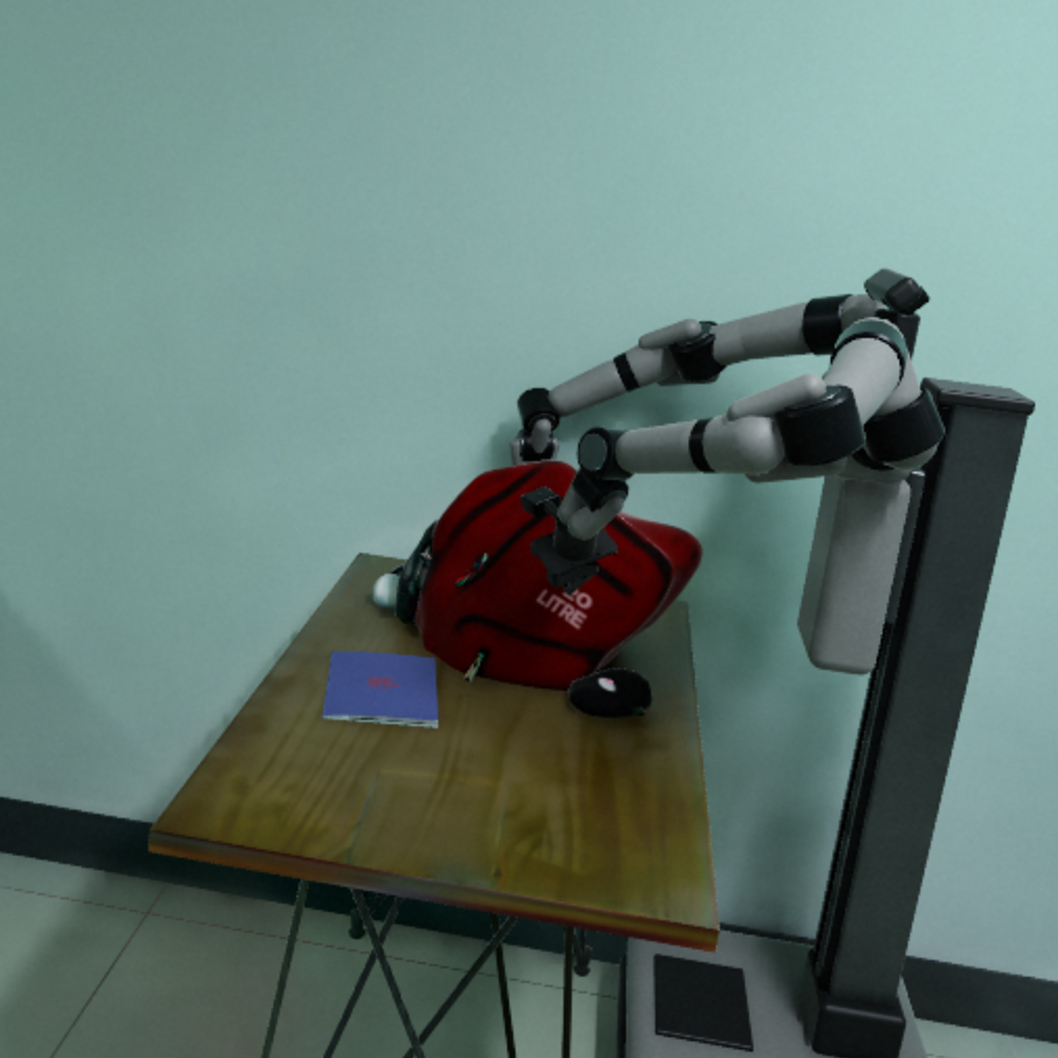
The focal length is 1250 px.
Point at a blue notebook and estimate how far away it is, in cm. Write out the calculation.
Position in the image: (349, 681)
Opposite edges: (327, 683), (436, 692)
Span in pixels = √((436 - 327)² + (692 - 683)²) = 109 px
Physical span ≈ 14.8 cm
Distance = focal length × physical span / span in pixels = 1250 × 14.8 / 109 = 169.7 cm
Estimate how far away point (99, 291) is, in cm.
223.3
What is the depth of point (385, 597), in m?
2.004
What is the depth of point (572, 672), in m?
1.779
